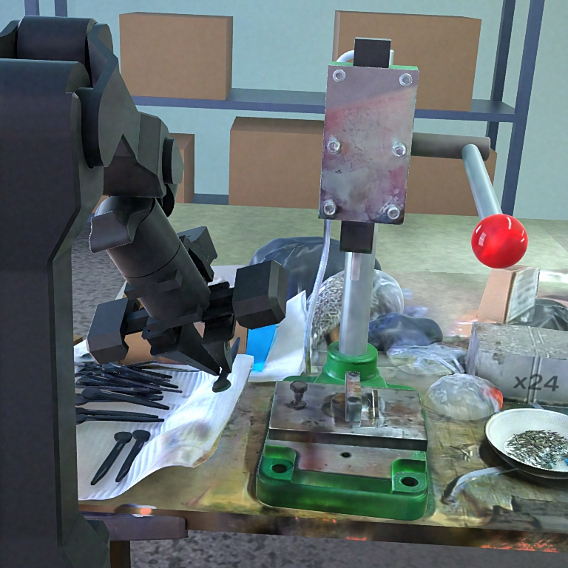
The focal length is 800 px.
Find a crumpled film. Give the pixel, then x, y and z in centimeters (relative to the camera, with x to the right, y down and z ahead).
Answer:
(428,357), at (18.2, 9.2, 100.0)

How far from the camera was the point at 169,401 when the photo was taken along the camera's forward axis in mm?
887

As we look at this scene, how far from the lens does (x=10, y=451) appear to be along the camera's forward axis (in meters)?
0.382

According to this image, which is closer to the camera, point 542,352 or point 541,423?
point 541,423

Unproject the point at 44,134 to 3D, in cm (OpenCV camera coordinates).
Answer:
(-10.0, -6.3, 33.2)

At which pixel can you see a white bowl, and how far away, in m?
[515, 419], 0.855 m

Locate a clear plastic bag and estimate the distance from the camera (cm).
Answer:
(461, 393), 87.9 cm

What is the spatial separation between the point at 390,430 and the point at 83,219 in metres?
0.461

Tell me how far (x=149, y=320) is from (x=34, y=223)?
349mm

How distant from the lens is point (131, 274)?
2.143 feet

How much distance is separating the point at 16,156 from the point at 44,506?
0.564 ft

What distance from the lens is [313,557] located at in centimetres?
146.1

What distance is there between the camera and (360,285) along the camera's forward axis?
2.806ft

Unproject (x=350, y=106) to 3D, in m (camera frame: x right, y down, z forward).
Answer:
(0.056, -0.150, 0.674)

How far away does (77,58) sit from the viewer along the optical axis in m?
0.409

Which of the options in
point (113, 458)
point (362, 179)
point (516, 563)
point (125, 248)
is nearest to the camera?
point (125, 248)

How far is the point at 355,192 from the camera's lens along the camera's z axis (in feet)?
2.293

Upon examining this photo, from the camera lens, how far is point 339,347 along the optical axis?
895 millimetres

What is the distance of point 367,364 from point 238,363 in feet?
0.484

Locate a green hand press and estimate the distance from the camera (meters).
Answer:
(329,458), 0.727 meters

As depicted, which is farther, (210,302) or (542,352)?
(542,352)

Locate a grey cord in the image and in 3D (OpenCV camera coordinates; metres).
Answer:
[327, 240], at (0.045, -0.045, 0.819)
